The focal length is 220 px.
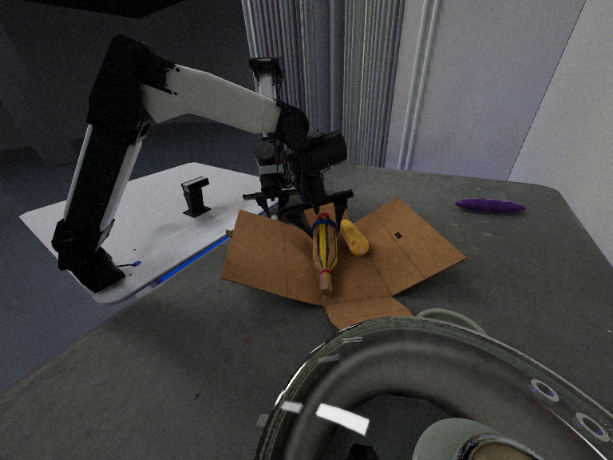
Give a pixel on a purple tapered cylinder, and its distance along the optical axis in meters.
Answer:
[473,203], 0.621 meters

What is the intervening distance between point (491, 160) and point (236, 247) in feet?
5.141

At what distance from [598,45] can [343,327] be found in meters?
1.204

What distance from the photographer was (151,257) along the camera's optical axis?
547 millimetres

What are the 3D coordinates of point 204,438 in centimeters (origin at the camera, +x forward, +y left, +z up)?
(25.6, 11.6, -23.8)

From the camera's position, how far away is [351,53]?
4.608ft

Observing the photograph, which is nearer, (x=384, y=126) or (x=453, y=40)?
(x=453, y=40)

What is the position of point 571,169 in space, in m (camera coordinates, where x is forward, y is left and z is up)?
(0.671, -0.791, 0.180)

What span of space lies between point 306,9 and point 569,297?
73.78 inches

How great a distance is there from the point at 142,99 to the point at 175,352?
0.373 m

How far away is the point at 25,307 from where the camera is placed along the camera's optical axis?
4.712ft

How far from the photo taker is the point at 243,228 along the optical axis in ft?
1.570

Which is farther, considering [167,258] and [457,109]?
[457,109]

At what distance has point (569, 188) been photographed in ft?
2.135

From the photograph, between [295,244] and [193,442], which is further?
[295,244]

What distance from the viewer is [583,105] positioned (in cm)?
70.0

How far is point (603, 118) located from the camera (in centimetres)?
58.4

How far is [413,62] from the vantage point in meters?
1.281
